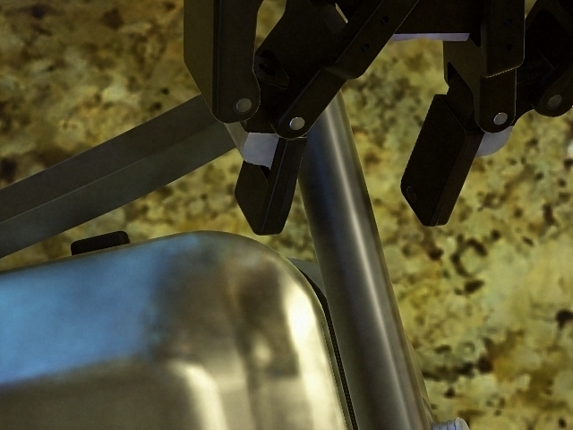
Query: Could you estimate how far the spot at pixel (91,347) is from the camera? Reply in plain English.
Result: I'd say 486 mm.
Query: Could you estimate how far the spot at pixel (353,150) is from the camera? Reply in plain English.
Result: I'd say 458 mm.
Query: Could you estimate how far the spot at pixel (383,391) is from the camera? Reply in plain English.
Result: I'd say 424 mm.
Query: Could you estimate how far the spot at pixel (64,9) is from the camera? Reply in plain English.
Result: I'd say 704 mm.
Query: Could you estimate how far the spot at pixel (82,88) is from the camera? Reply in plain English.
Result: I'd say 688 mm.
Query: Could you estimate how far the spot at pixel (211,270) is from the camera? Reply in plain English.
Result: I'd say 511 mm.
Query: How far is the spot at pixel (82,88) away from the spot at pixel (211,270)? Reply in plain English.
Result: That's roughly 204 mm.
